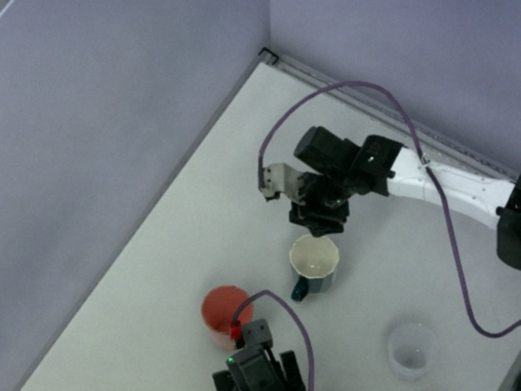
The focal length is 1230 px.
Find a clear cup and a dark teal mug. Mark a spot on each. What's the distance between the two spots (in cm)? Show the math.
Clear cup: at (409, 363), depth ≈ 213.9 cm
Dark teal mug: at (309, 270), depth ≈ 222.8 cm
Offset in the image plane ≈ 22.8 cm
Depth offset = 222.8 - 213.9 = 8.9 cm
Distance = sqrt(offset in the image plane^2 + depth offset^2) = sqrt(22.8^2 + 8.9^2) = 24.5 cm
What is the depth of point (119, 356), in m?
2.191
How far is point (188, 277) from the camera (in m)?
2.246
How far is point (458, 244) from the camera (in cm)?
223.7
